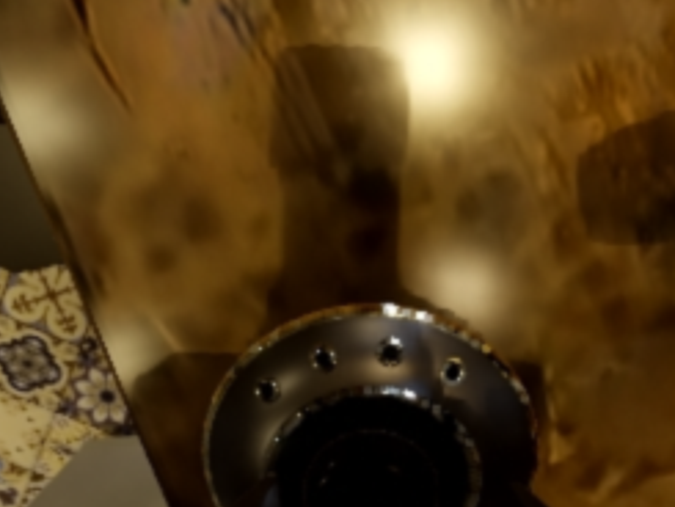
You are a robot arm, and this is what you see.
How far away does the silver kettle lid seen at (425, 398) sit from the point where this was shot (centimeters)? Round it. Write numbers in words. ten centimetres
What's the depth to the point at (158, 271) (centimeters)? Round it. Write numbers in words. twelve centimetres
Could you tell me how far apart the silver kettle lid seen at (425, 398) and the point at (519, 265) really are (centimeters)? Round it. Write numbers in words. four centimetres
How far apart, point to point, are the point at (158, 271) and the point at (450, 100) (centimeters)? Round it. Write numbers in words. eight centimetres
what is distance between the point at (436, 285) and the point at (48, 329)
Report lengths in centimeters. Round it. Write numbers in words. one hundred thirty-six centimetres
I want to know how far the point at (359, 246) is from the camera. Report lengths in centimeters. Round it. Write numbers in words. eleven centimetres
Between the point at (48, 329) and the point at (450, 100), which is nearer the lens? the point at (450, 100)
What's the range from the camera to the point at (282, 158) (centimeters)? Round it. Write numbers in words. eleven centimetres
